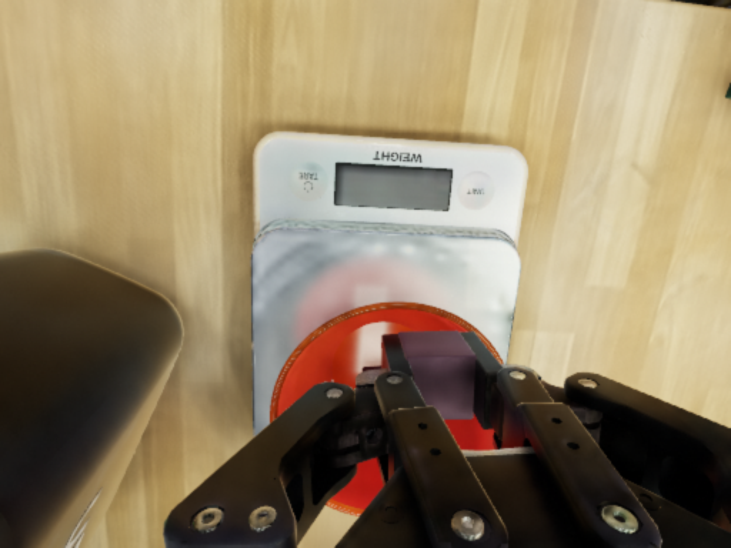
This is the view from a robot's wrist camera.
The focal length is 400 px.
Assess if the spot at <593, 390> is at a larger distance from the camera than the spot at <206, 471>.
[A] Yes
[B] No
[B]
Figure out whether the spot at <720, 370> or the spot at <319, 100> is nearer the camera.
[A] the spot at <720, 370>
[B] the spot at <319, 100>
[B]
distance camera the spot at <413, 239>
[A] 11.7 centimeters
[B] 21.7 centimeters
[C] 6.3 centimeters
[B]
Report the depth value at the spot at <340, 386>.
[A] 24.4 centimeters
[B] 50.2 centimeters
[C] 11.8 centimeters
[C]
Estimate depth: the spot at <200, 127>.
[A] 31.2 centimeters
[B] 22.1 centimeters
[B]
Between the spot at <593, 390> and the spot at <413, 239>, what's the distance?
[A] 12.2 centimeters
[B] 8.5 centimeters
[A]
